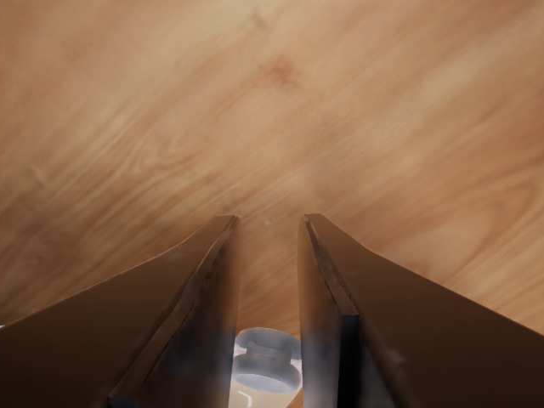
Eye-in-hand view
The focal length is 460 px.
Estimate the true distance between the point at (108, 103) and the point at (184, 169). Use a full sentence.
The point at (108, 103) and the point at (184, 169) are 2.8 centimetres apart.
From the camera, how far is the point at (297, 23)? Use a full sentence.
The point at (297, 23) lies at roughly 11.9 centimetres from the camera.
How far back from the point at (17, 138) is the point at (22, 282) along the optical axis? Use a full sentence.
The camera's distance to the point at (22, 282) is greater than its distance to the point at (17, 138) by 2.4 centimetres.
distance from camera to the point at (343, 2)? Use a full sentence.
From the viewpoint of this photo, the point at (343, 2) is 11.7 centimetres away.
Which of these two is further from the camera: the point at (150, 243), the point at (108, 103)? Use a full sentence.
Of the pair the point at (150, 243) and the point at (108, 103), the one farther out is the point at (150, 243).
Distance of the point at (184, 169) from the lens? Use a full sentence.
The point at (184, 169) has a depth from the camera of 13.8 centimetres.
